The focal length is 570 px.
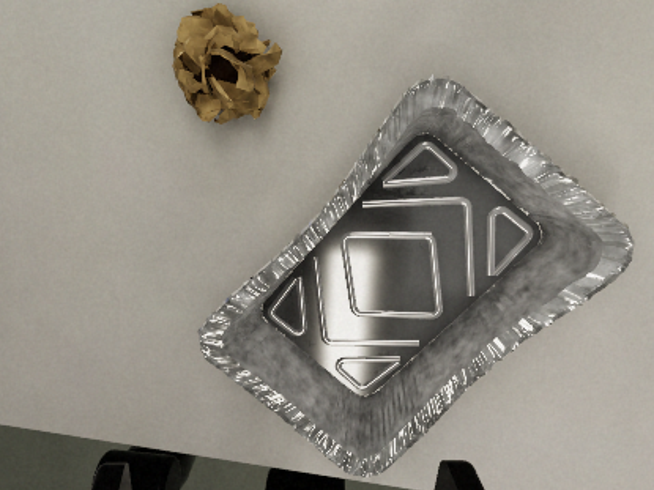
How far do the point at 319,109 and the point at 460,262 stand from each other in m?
0.135

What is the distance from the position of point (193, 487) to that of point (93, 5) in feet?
4.266

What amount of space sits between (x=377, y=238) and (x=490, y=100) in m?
0.106

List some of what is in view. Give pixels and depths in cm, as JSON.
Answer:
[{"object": "silver foil tray", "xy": [475, 202], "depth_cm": 37.4}, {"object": "brown crumpled paper ball", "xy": [230, 54], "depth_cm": 31.4}]

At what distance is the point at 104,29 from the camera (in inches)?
13.95

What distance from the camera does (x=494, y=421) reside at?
41.8 centimetres

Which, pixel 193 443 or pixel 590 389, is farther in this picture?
pixel 193 443

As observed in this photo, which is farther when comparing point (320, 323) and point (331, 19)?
point (320, 323)

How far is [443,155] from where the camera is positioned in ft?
1.199

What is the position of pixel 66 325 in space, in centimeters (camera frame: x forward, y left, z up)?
(41.7, 20.4, -6.3)

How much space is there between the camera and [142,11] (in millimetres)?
351

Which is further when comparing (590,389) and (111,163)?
(590,389)

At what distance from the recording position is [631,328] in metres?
0.393

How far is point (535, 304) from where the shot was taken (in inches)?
13.63

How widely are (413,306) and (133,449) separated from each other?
55.2 cm

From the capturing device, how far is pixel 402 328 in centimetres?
40.1

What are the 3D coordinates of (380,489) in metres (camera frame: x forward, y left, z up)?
(1.342, -0.119, -0.577)

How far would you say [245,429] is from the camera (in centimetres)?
43.3
